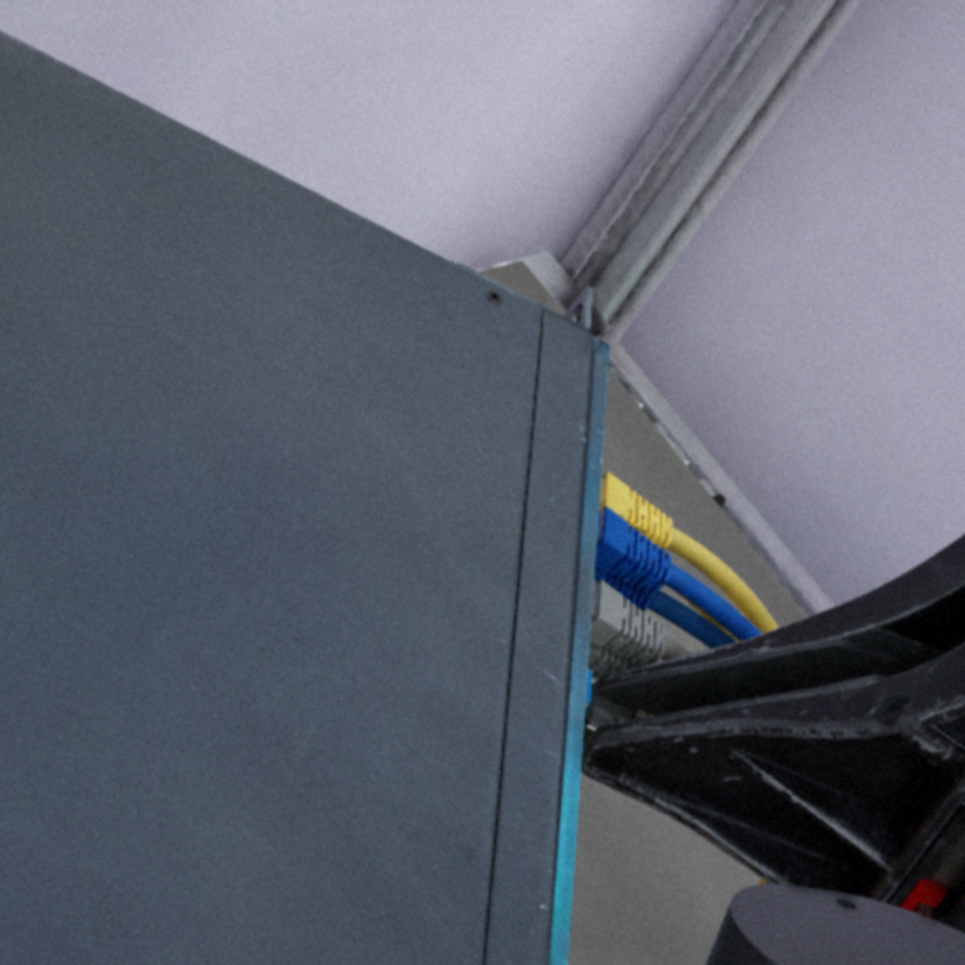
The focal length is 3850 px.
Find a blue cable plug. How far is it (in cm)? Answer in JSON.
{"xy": [649, 572], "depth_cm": 97.3}
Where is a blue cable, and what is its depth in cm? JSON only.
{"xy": [692, 625], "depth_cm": 98.7}
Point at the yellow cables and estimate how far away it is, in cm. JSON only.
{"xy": [736, 590], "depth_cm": 100.1}
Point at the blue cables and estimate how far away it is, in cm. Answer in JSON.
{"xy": [687, 583], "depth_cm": 97.8}
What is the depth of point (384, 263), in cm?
97.0
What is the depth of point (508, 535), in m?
0.923
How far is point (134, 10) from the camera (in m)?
1.188
